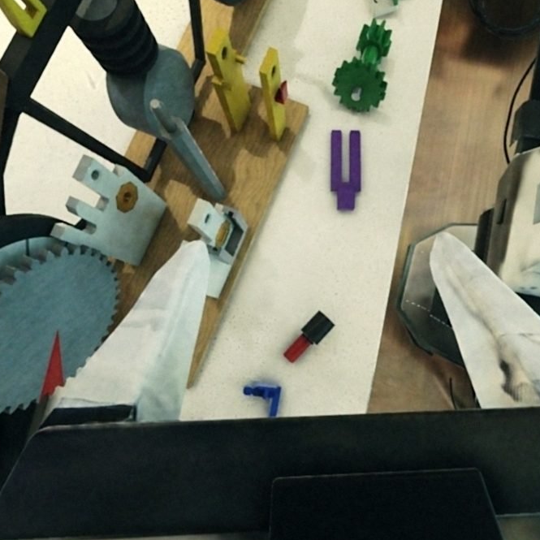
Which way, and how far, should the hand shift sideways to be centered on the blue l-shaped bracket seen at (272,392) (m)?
0.044 meters left, more or less.
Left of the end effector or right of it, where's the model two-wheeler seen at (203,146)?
Left, I think.
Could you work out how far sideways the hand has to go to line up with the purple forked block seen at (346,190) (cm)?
Just about 5.0 centimeters right.
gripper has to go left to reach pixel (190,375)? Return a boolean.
true
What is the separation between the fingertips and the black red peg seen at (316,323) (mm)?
211 millimeters in a straight line.
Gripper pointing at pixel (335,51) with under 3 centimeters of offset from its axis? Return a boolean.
false
